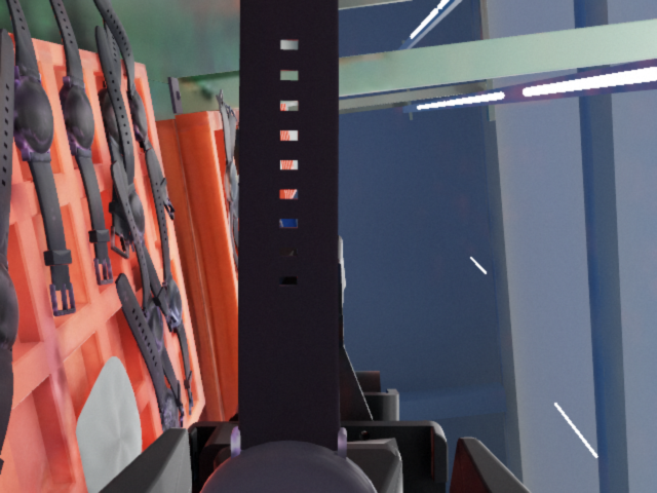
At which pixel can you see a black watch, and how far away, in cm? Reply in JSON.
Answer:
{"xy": [288, 378], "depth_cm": 15.5}

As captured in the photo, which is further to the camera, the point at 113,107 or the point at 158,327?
the point at 158,327

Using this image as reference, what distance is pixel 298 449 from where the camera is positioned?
0.15 meters

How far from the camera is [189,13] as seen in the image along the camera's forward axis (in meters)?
1.00

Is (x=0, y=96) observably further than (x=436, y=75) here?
No

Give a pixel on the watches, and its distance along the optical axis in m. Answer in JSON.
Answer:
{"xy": [232, 191], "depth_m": 0.737}

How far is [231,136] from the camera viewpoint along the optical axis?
2.589ft

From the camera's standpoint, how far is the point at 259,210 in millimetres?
150

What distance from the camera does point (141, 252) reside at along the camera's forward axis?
51.4 cm

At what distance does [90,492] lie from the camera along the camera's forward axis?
0.39m

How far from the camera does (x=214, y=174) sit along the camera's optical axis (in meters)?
0.71

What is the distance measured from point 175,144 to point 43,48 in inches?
11.97

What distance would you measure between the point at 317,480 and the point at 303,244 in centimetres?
5.3

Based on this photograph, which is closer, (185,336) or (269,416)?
(269,416)

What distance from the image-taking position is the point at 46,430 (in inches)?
14.44

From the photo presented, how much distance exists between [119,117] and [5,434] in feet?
0.91

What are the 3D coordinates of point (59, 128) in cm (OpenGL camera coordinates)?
(-16.4, 7.1, -40.9)

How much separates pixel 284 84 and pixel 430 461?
17.0cm

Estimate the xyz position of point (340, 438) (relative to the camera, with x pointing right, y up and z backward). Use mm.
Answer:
(3, -44, -154)
